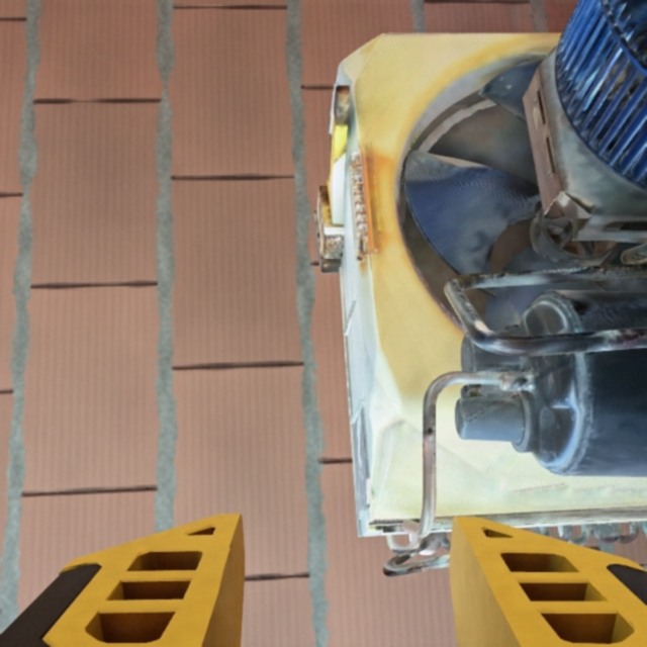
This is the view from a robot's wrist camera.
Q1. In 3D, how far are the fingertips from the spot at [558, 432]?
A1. roughly 31.5 centimeters

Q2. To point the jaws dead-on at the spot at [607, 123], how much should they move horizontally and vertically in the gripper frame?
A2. right by 16.7 centimeters / up by 2.9 centimeters

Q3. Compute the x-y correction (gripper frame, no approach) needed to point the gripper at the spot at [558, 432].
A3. right by 13.0 centimeters / down by 13.0 centimeters

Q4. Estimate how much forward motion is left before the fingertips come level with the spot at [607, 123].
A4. roughly 35.1 centimeters

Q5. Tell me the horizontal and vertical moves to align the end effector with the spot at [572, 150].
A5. right by 16.0 centimeters / up by 0.6 centimeters

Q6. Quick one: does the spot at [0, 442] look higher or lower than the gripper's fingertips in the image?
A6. higher

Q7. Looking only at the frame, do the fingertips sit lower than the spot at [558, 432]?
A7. yes

